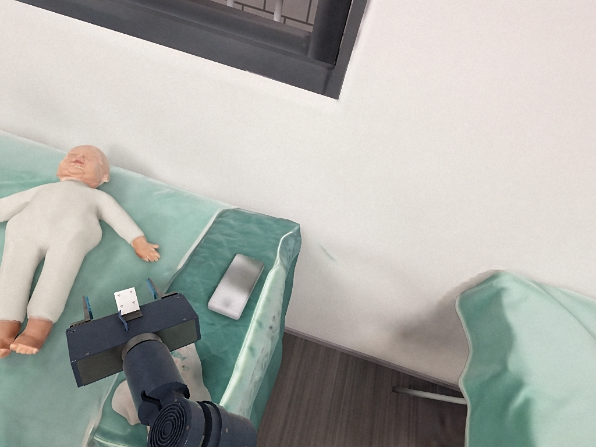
Question: Find the depth of the baby doll near (59,217). Measure in millimetres. Digits only.
Answer: 739

Question: Distance of the spot at (167,56) from camera < 1000 millimetres? Reply YES or NO.
Answer: YES.

Question: Quick one: depth of the spot at (451,259) in millimetres? Digits only.
Answer: 954

